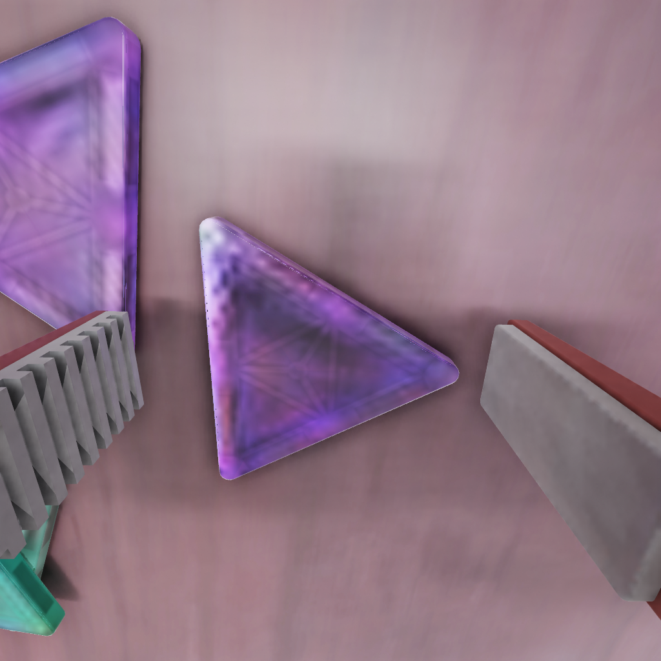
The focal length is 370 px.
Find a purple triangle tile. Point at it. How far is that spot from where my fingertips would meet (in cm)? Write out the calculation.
Where the fingertips would meet: at (314, 362), depth ≈ 7.4 cm
Purple triangle tile: at (275, 336), depth ≈ 8.8 cm
Forward = object depth − fingertip depth = 8.8 − 7.4 = 1.4 cm
Right of the fingertips ≈ -1.0 cm
Down from the fingertips ≈ -0.5 cm
Total distance = √(forward² + right² + down²) = √(1.4² + (-1.0)² + (-0.5)²) = 1.8 cm
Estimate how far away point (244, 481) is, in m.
0.11
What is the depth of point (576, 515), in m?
0.05
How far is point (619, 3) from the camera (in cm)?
7.1
